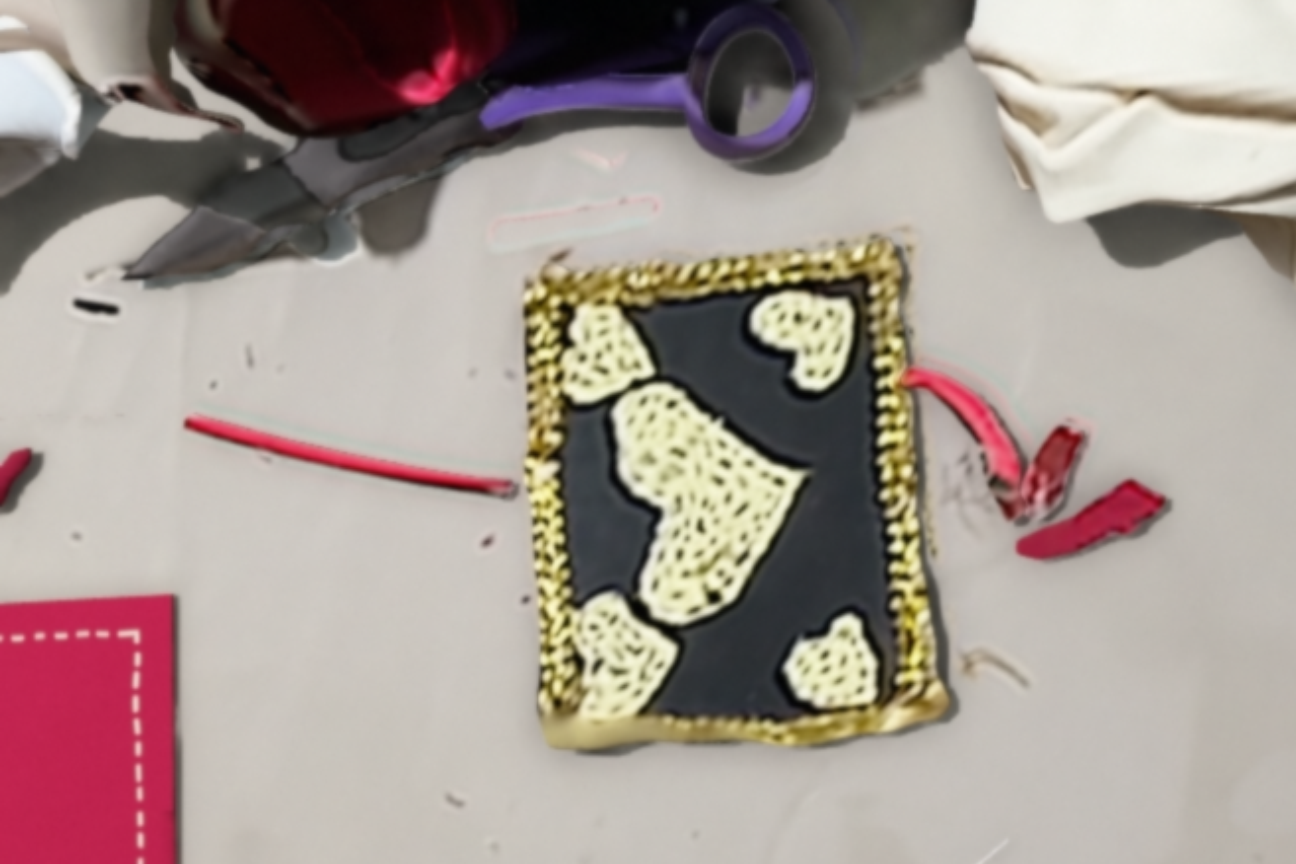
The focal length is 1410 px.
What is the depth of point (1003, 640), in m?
0.355
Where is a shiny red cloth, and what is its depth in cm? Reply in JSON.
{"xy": [429, 20], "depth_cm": 35.2}
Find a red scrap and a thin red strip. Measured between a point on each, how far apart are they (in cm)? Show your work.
Red scrap: pixel (1135, 502), depth ≈ 35.3 cm
Thin red strip: pixel (496, 486), depth ≈ 36.4 cm
Offset across the image ≈ 16.2 cm
Depth offset = 36.4 − 35.3 = 1.1 cm
Total distance = √(offset across the image² + depth offset²) = √(16.2² + 1.1²) = 16.2 cm
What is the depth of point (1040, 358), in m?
0.362
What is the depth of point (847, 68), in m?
0.373
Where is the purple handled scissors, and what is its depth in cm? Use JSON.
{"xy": [259, 194], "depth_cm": 37.4}
